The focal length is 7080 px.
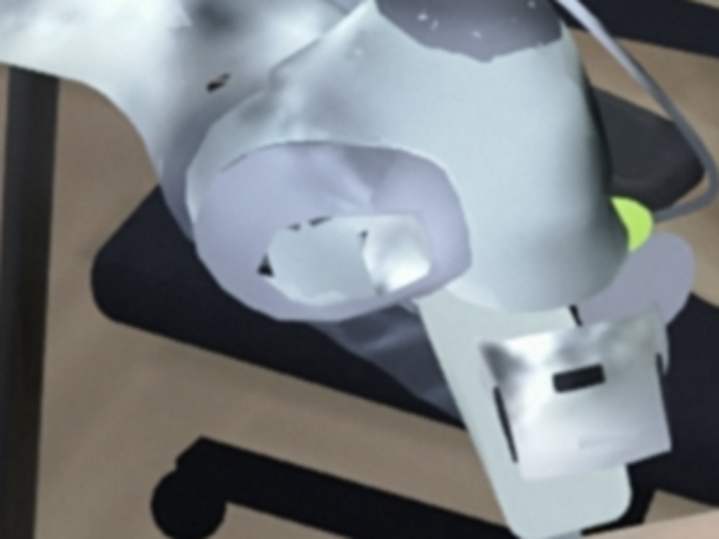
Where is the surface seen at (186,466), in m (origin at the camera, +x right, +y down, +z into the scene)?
(-0.120, 0.136, 4.907)

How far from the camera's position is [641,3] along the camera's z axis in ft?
15.613

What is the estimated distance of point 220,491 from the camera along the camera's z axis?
16.077 feet

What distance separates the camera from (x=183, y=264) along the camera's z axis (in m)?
4.484

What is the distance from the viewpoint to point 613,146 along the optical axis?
13.807ft

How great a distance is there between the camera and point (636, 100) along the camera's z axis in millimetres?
4509

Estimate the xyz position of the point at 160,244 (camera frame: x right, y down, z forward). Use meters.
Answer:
(-0.126, -0.016, 4.499)

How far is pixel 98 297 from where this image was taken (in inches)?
177.44

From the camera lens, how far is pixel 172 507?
4926mm

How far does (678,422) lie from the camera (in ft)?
14.347

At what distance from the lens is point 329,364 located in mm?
4450
